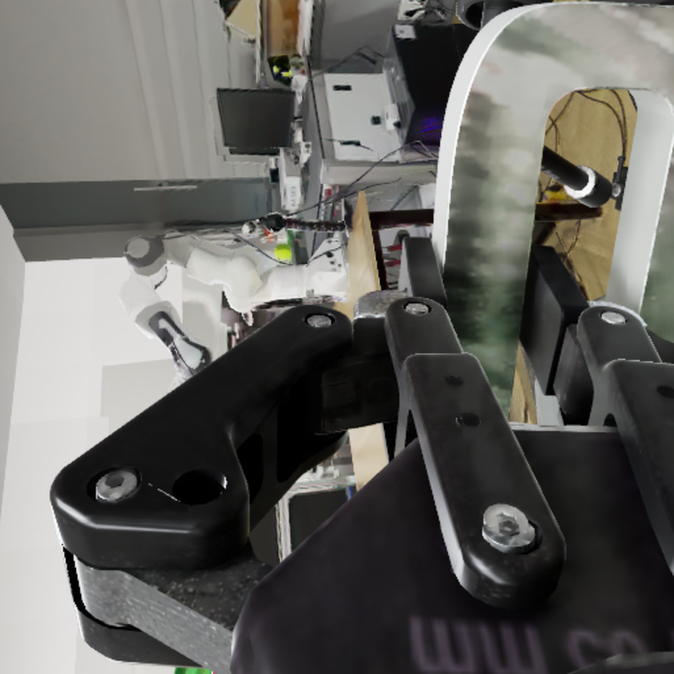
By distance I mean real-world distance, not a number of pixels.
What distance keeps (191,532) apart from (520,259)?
100 mm

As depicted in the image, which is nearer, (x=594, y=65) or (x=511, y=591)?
(x=511, y=591)

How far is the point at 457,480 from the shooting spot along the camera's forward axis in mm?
79

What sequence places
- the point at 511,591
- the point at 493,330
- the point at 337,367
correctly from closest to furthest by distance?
the point at 511,591, the point at 337,367, the point at 493,330

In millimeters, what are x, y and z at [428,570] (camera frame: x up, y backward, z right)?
(-26, -76, 11)

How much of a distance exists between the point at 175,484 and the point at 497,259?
0.09 metres

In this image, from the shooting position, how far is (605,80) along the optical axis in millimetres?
131

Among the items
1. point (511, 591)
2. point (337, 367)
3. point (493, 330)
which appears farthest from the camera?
point (493, 330)

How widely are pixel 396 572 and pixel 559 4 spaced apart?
11.1 cm

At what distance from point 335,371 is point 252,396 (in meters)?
0.02

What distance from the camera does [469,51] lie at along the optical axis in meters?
0.14

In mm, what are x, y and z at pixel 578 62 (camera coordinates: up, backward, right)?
(57, -129, 50)

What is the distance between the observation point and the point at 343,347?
116 mm

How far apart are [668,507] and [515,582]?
0.02 metres

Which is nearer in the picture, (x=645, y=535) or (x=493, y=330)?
(x=645, y=535)

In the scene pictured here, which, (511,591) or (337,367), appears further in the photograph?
(337,367)

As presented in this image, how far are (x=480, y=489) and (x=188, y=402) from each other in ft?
0.14

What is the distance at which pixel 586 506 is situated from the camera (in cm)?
8.4

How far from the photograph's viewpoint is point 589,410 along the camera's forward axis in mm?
129

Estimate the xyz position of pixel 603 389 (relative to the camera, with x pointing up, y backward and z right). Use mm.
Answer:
(-8, -105, 44)

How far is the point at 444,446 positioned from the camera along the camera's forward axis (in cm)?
8.4

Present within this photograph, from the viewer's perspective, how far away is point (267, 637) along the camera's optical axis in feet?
0.23

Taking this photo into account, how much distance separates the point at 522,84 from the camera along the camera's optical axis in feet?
0.43
